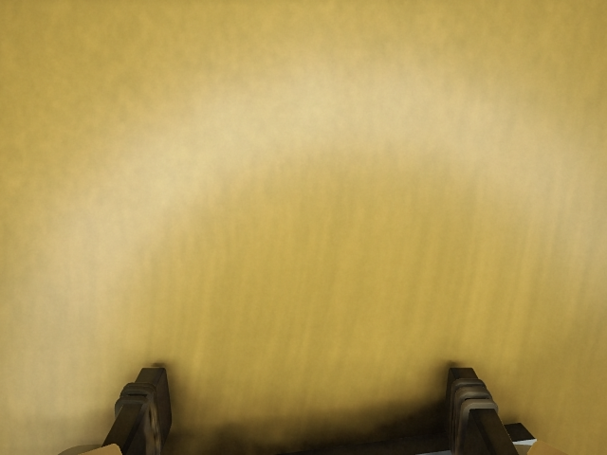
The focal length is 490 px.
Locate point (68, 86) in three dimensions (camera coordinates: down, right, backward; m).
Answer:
(-0.041, -0.068, -0.141)

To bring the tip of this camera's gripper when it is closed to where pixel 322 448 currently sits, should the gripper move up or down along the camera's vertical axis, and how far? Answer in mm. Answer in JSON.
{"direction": "down", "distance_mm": 23}

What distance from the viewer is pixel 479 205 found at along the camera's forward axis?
0.480 ft

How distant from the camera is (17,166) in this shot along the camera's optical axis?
0.143 metres

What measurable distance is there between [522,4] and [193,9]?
0.095 metres

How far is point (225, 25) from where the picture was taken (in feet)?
0.459

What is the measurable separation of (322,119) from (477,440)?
9.5cm

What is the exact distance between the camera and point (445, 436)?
0.150 metres

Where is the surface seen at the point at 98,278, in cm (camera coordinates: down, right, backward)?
(1.5, -6.2, -14.7)

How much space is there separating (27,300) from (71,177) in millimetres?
40

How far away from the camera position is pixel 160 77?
0.141 meters

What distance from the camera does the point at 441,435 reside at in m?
0.151

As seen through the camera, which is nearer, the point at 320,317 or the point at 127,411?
the point at 127,411

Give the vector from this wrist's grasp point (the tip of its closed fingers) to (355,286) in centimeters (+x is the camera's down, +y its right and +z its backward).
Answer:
(-2.9, 1.5, 1.2)

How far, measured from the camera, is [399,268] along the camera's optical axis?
0.148 m

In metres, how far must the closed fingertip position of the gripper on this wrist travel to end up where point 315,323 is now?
0.021

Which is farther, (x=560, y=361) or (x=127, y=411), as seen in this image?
(x=560, y=361)

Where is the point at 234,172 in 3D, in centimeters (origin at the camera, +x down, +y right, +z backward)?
(-1.6, -2.0, -14.4)

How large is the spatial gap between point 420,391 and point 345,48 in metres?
0.107

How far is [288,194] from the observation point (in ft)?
0.476

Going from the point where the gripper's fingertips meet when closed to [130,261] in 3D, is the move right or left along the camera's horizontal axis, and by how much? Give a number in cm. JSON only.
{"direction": "left", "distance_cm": 5.3}

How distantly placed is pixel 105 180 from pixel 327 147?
6.7cm

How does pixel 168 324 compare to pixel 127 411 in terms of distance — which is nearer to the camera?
pixel 127 411

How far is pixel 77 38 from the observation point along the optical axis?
0.140 metres

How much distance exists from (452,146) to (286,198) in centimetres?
5.2
